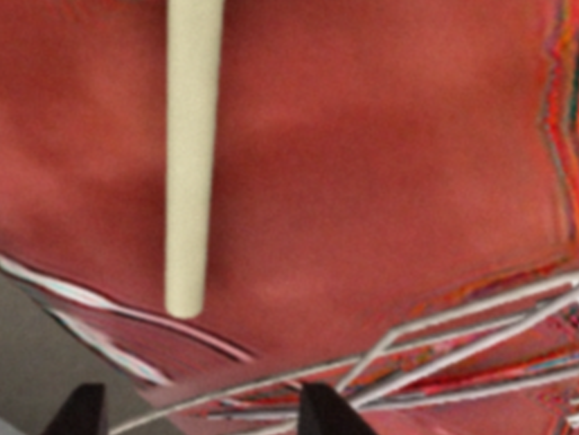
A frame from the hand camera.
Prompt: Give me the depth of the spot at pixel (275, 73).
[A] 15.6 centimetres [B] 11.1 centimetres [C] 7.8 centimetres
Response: A

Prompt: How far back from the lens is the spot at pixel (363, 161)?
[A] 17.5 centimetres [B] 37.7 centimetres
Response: A

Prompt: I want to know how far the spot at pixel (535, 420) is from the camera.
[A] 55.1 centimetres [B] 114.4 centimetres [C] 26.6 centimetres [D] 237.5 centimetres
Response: C

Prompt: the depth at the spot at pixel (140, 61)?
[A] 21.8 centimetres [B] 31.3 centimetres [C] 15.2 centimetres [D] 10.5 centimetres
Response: C

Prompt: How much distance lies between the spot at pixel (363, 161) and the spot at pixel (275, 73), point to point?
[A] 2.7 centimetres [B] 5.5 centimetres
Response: A

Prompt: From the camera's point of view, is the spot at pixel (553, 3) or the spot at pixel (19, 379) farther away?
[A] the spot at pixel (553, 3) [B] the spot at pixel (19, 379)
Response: B

